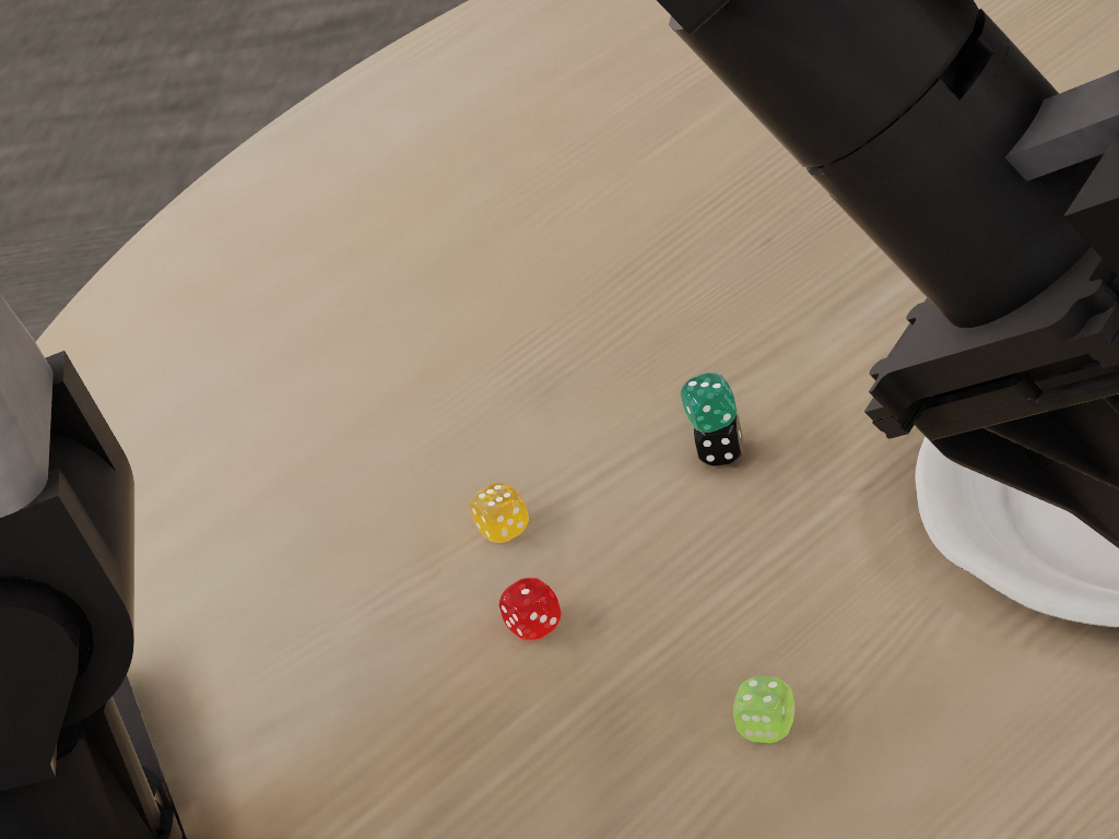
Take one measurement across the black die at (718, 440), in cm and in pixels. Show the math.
Physical size: about 1.5 cm
Opposite edges: (696, 446), (741, 436)
Size in pixels = sqrt((741 - 696)^2 + (446 - 436)^2) = 46 px
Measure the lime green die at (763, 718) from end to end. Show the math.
Physical size: about 1.9 cm
Opposite edges: (763, 676), (763, 742)
Size in pixels = 742 - 676 = 66 px
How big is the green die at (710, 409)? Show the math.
Physical size: about 1.9 cm
Opposite edges: (699, 374), (717, 429)
Size in pixels = sqrt((717 - 699)^2 + (429 - 374)^2) = 58 px
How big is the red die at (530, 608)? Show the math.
Physical size: about 1.9 cm
Opposite edges: (513, 583), (547, 634)
Size in pixels = sqrt((547 - 513)^2 + (634 - 583)^2) = 61 px
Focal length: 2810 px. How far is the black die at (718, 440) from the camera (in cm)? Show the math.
Depth = focal length * physical size / size in pixels = 2810 * 1.5 / 46 = 91.6 cm
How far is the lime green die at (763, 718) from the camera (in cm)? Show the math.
Depth = focal length * physical size / size in pixels = 2810 * 1.9 / 66 = 80.9 cm
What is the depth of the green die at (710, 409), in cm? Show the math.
Depth = focal length * physical size / size in pixels = 2810 * 1.9 / 58 = 92.1 cm
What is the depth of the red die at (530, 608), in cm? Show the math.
Depth = focal length * physical size / size in pixels = 2810 * 1.9 / 61 = 87.5 cm
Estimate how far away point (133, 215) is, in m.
2.65
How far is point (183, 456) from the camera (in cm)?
97.4
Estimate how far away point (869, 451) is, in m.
0.89
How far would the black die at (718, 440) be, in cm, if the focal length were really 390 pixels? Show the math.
Depth = focal length * physical size / size in pixels = 390 * 1.5 / 46 = 12.7 cm
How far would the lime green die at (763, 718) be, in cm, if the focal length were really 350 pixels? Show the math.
Depth = focal length * physical size / size in pixels = 350 * 1.9 / 66 = 10.1 cm
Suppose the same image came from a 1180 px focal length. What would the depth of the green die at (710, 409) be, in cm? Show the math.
Depth = focal length * physical size / size in pixels = 1180 * 1.9 / 58 = 38.7 cm
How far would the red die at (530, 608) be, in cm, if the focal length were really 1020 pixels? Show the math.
Depth = focal length * physical size / size in pixels = 1020 * 1.9 / 61 = 31.8 cm
